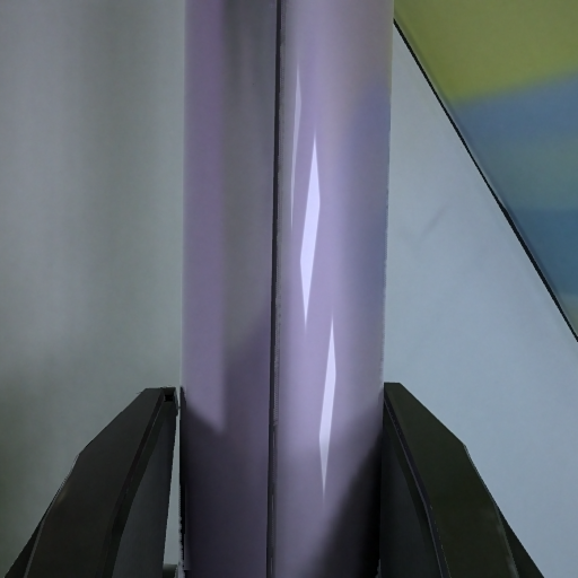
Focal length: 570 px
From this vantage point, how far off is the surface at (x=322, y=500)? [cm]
6.9cm.
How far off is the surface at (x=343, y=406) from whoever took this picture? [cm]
7.0cm.
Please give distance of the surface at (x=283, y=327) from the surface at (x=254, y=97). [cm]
2.7cm.
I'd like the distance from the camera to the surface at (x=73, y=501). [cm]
6.2cm.
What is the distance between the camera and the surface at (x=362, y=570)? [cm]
7.4cm.
